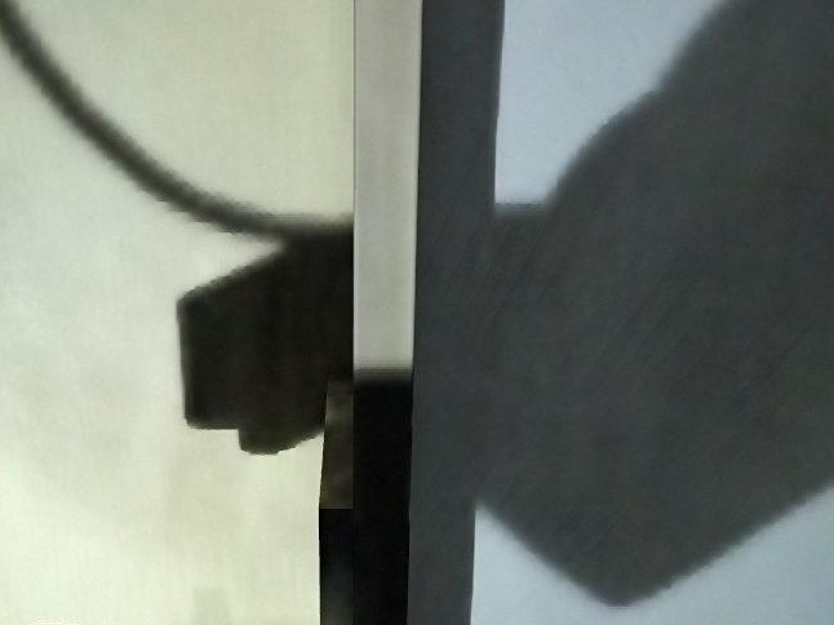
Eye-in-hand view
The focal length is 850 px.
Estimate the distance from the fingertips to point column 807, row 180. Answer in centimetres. 12.0 cm
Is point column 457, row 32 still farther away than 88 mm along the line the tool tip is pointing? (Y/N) N
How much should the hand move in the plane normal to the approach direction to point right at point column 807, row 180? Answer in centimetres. right: 8.7 cm, then up: 6.1 cm
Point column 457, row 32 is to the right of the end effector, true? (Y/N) Y
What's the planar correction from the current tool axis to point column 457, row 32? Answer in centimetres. right: 1.6 cm, then up: 8.9 cm
